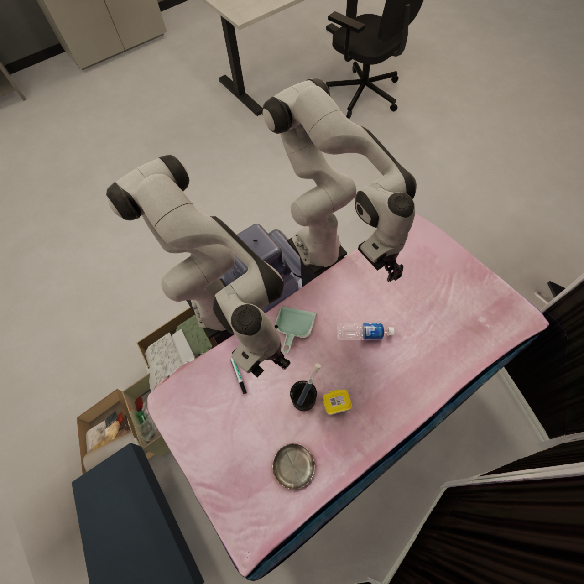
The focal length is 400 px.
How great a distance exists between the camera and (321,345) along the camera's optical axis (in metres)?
1.508

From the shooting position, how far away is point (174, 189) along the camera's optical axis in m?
0.941

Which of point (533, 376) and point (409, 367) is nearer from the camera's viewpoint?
point (409, 367)

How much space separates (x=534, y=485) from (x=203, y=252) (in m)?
1.125

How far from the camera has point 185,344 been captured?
192.3 centimetres

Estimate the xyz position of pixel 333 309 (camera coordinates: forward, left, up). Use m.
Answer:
(1.577, -0.164, -0.070)

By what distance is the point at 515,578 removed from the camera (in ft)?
2.763

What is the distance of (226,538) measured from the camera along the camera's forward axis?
122.4 cm

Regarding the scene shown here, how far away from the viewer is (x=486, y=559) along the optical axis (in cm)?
101.1

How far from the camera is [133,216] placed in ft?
3.325

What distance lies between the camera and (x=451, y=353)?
57.75 inches

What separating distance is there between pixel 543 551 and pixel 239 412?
0.924 m

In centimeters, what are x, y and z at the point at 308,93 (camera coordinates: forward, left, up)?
(108.0, -4.4, 54.0)

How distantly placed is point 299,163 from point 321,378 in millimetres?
757

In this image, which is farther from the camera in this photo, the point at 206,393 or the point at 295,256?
the point at 295,256

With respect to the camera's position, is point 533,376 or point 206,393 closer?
point 206,393

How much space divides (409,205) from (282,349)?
74.6 centimetres
